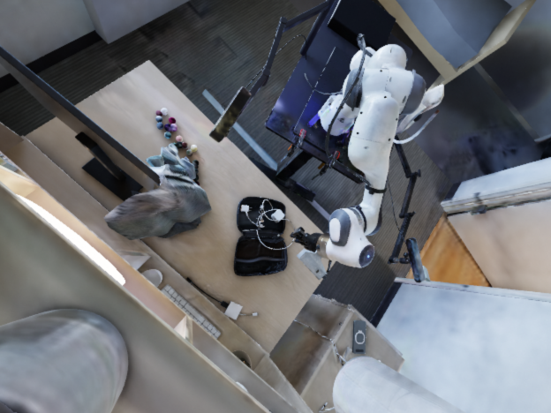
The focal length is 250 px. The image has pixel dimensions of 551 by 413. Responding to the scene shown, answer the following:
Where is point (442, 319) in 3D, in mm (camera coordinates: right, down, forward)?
(1040, 704, 1569)

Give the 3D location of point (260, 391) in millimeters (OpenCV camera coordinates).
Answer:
(-32, 396, 543)

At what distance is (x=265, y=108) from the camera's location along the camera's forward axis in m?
2.093

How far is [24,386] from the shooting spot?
5.18 inches

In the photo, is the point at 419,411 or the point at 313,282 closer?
the point at 419,411

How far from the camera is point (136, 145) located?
40.32 inches

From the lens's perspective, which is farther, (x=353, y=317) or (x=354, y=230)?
(x=353, y=317)

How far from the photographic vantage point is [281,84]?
7.168 ft

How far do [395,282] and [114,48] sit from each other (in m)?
2.793

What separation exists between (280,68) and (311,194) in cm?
115.1

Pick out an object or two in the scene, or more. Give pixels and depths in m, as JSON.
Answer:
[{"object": "black portable bag", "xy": [249, 264], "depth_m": 1.069}, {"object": "black monitor", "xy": [117, 172], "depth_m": 0.889}]

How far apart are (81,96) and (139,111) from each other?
1006 millimetres

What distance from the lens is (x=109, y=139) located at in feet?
1.802

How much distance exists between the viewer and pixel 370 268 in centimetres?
211.7

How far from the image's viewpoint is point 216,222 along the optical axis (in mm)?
1064

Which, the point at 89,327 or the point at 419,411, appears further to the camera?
the point at 419,411

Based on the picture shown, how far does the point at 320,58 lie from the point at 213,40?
1.136 metres

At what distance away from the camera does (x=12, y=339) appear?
0.163 metres
